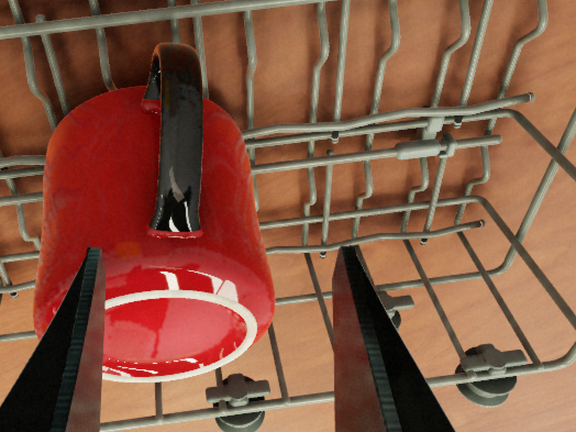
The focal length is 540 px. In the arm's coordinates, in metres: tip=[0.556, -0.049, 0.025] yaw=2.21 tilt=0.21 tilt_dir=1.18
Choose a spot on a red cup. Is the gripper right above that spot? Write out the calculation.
Red cup: pixel (199, 256)
Spot straight below the gripper: (197, 150)
Error right in the picture ≈ -0.002 m
Error up in the picture ≈ -0.025 m
Picture right, in the arm's axes = (cos(yaw), sin(yaw)) = (cos(2.21), sin(2.21)) = (-0.597, 0.803)
Picture up, in the arm's axes = (-sin(yaw), cos(yaw)) = (-0.803, -0.597)
Move = error right × picture right + error up × picture up = -0.002 × (-0.597, 0.803) + (-0.025) × (-0.803, -0.597) = (0.021, 0.013) m
Goal = tip + move = (0.556, -0.049) + (0.021, 0.013) = (0.577, -0.036) m
Length of the move = √(0.021² + 0.013²) = 0.025 m
Lined up (within 0.02 m)? 0.025 ≥ 0.02, so no
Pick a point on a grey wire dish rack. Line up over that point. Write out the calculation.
Grey wire dish rack: pixel (476, 380)
Spot straight below the gripper: (197, 150)
Error right in the picture ≈ 0.127 m
Error up in the picture ≈ -0.133 m
Picture right, in the arm's axes = (cos(yaw), sin(yaw)) = (cos(2.21), sin(2.21)) = (-0.597, 0.803)
Picture up, in the arm's axes = (-sin(yaw), cos(yaw)) = (-0.803, -0.597)
Move = error right × picture right + error up × picture up = 0.127 × (-0.597, 0.803) + (-0.133) × (-0.803, -0.597) = (0.031, 0.181) m
Goal = tip + move = (0.556, -0.049) + (0.031, 0.181) = (0.587, 0.132) m
Length of the move = √(0.031² + 0.181²) = 0.184 m
Already lined up (within 0.02 m)? 0.184 ≥ 0.02, so no
